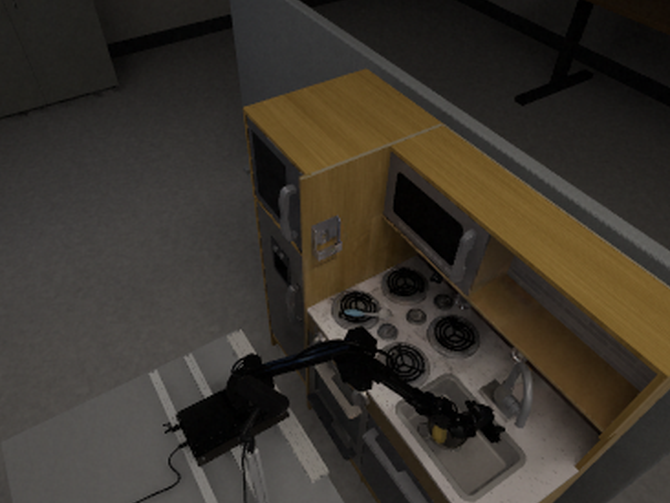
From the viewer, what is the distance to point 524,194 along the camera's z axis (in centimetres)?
106.8

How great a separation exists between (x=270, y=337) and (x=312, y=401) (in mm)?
456

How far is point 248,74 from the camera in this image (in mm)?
2369

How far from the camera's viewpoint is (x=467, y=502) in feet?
3.548

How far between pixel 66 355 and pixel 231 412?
1255 millimetres

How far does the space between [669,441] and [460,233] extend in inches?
25.36

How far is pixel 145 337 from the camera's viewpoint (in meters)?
2.047

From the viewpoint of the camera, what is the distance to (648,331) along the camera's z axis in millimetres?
842

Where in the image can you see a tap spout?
(522, 414)

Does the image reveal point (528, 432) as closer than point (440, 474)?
No

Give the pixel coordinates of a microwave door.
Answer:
[454, 240]

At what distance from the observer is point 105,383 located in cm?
190.3

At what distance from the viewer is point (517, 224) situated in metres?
1.008

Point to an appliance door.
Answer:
[264, 158]

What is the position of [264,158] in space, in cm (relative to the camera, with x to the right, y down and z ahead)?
(-17.6, -23.1, 128.0)

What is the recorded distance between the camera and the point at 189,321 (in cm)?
210.8

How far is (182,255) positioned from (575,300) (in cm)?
184.7

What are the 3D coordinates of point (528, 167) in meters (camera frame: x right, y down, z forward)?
(0.432, -0.189, 1.183)

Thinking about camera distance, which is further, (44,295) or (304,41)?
(44,295)

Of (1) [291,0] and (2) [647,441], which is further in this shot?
(1) [291,0]
